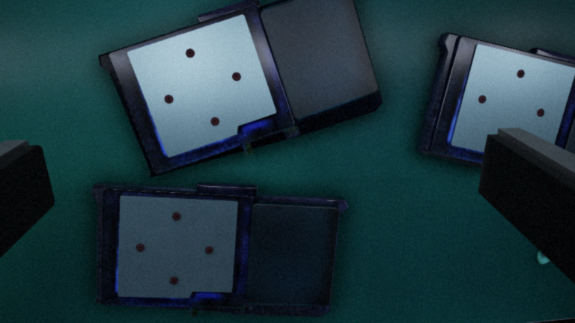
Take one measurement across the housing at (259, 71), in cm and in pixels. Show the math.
Actual span ≈ 11.6 cm
Endpoints: (128, 118), (364, 35)
Span in pixels = √((364 − 128)² + (118 − 35)²) = 250 px
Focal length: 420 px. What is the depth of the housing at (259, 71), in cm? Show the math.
Depth = focal length × actual span / span in pixels = 420 × 11.6 / 250 = 19.5 cm
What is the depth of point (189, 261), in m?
0.207
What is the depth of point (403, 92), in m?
0.220
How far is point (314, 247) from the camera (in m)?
0.213
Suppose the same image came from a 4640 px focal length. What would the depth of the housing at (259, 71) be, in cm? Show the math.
Depth = focal length × actual span / span in pixels = 4640 × 11.6 / 250 = 215.3 cm
